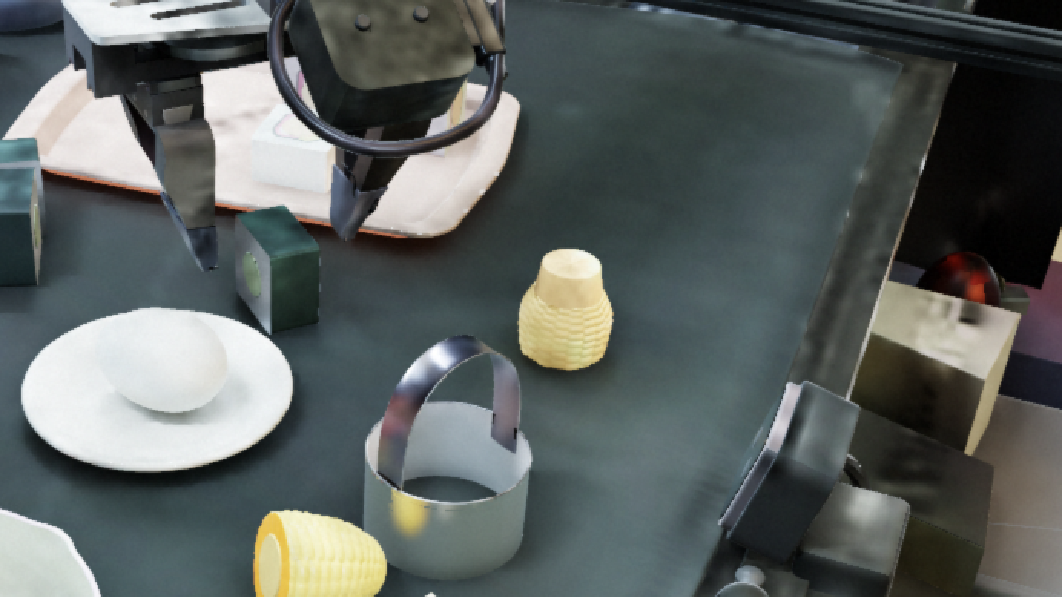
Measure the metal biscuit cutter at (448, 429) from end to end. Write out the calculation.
Real size ≈ 8.1 cm
Opposite edges: (443, 579), (452, 337)
Size in the image = √((452 − 443)² + (579 − 337)²) = 242 px
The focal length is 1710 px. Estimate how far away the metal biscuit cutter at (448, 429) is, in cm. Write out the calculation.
Depth = focal length × real size / size in the image = 1710 × 8.1 / 242 = 57.2 cm
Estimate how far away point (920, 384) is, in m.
0.990
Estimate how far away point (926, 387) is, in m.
0.988
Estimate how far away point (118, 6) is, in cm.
59.4
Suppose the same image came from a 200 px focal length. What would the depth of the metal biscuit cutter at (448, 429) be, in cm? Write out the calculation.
Depth = focal length × real size / size in the image = 200 × 8.1 / 242 = 6.7 cm
